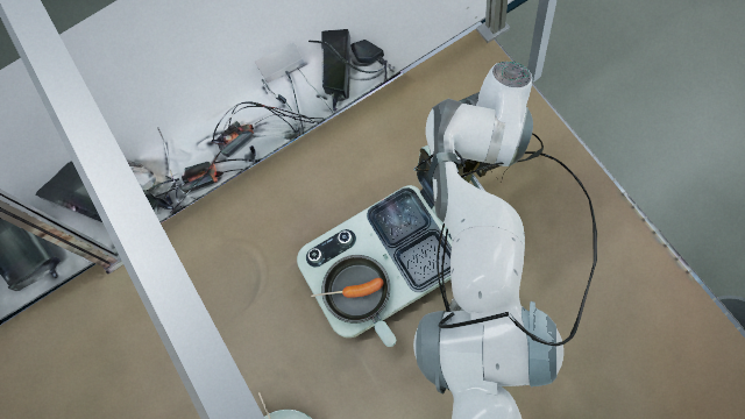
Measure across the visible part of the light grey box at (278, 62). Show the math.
Real span ≈ 12.4 cm
Edge pixels: (260, 72), (300, 52)
Span in the image = √((300 − 260)² + (72 − 52)²) = 45 px
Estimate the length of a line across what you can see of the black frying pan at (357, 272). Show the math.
Real span ≈ 15.2 cm
Edge pixels: (324, 305), (388, 299)
Span in the image = √((388 − 324)² + (305 − 299)²) = 64 px
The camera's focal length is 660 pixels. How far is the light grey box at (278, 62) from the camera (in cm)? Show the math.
Distance from the camera = focal length × real span ÷ span in the image = 660 × 12.4 ÷ 45 = 181.9 cm
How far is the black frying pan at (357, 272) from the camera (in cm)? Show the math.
Distance from the camera = focal length × real span ÷ span in the image = 660 × 15.2 ÷ 64 = 156.8 cm
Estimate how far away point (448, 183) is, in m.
1.063
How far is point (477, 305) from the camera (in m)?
0.947
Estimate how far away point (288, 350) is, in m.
1.625
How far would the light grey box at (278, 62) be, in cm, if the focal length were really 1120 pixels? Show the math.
Distance from the camera = focal length × real span ÷ span in the image = 1120 × 12.4 ÷ 45 = 308.6 cm
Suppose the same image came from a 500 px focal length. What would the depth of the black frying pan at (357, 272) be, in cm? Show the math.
Distance from the camera = focal length × real span ÷ span in the image = 500 × 15.2 ÷ 64 = 118.8 cm
